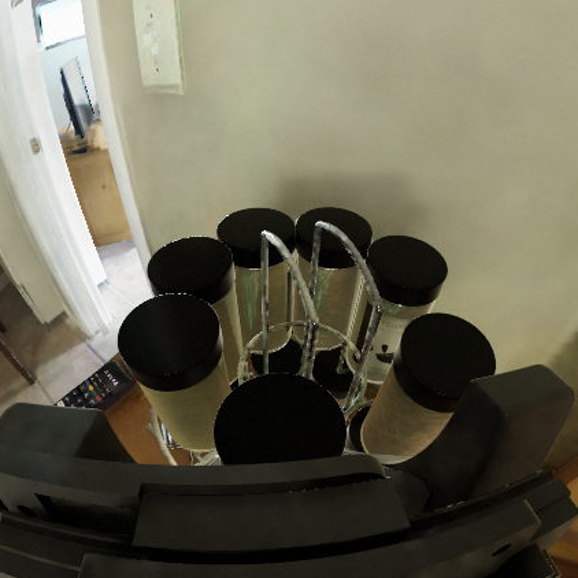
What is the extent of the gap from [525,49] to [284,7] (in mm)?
168

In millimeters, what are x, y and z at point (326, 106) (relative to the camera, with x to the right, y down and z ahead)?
(29, -136, 235)

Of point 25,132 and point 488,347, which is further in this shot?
point 25,132

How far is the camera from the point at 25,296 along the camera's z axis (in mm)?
1308

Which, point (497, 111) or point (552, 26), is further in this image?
point (497, 111)

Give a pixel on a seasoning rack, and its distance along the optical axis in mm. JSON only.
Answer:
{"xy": [306, 365], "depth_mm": 135}

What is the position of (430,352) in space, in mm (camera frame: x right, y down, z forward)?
(58, 26, 134)

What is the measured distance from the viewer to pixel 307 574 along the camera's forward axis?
24 mm

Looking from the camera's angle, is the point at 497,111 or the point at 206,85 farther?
the point at 206,85

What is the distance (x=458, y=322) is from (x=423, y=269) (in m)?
0.04

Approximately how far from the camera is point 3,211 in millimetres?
1037

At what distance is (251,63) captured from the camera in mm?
242

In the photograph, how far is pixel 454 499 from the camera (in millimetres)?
54

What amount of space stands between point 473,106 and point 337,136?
0.10 metres

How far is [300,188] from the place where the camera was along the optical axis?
298 millimetres

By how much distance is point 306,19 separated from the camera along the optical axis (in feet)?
0.64

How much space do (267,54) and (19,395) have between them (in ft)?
5.51

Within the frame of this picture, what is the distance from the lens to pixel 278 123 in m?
0.27
